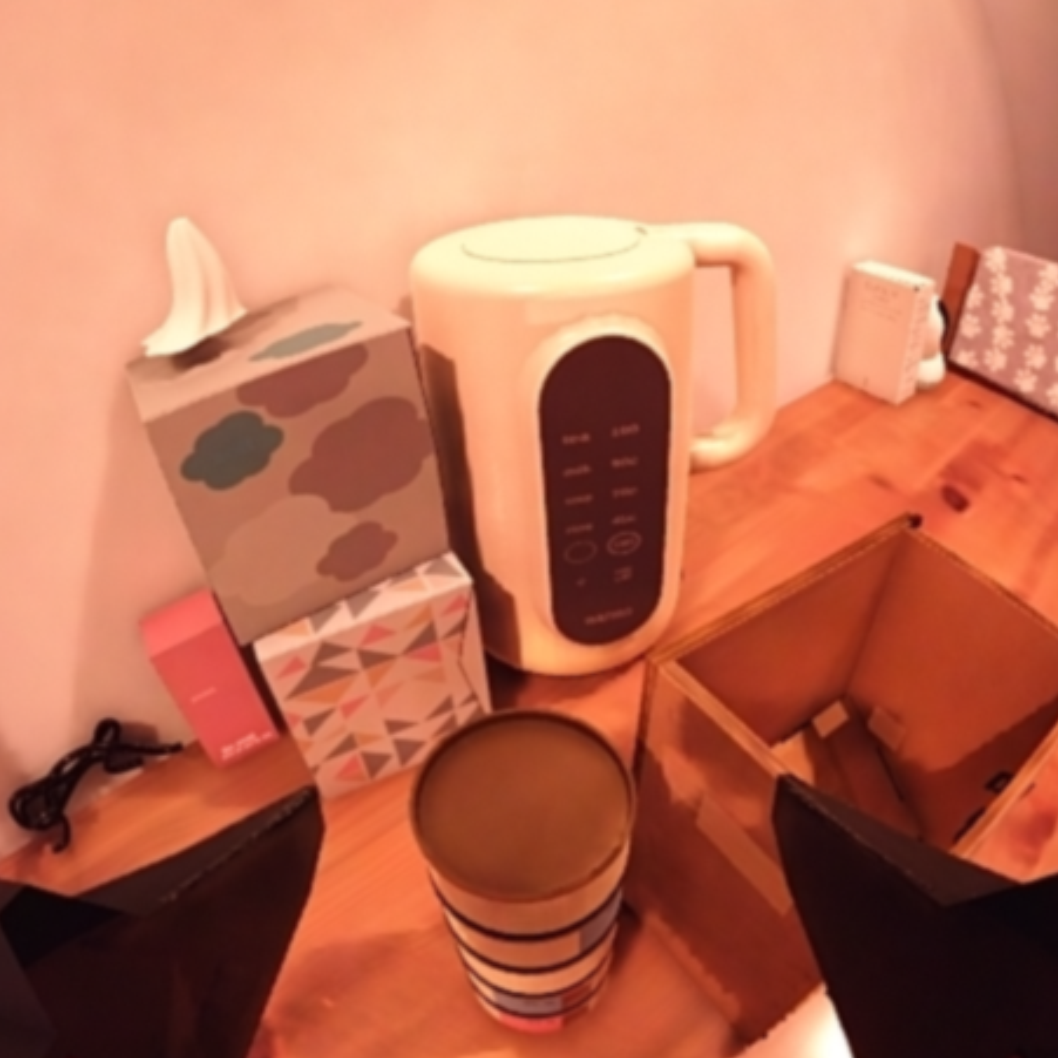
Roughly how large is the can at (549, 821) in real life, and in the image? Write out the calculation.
True size ~ 6.5 cm
Edge pixels: (410, 821), (633, 821)
Size in pixels = 633 - 410 = 223 px
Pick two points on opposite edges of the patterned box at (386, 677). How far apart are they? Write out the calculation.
True size ~ 11.0 cm
Edge pixels: (286, 724), (480, 635)
Size in pixels = sqrt((480 - 286)**2 + (724 - 635)**2) = 213 px
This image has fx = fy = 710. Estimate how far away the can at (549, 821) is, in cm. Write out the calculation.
Depth = focal length * true size / size in pixels = 710 * 6.5 / 223 = 20.7 cm
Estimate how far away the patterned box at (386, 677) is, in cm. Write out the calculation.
Depth = focal length * true size / size in pixels = 710 * 11.0 / 213 = 36.7 cm
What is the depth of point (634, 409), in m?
0.312
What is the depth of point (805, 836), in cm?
11.1
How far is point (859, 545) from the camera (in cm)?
25.9
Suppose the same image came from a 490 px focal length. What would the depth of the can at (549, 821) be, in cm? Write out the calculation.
Depth = focal length * true size / size in pixels = 490 * 6.5 / 223 = 14.3 cm
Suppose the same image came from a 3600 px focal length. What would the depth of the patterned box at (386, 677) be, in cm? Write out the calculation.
Depth = focal length * true size / size in pixels = 3600 * 11.0 / 213 = 185.9 cm
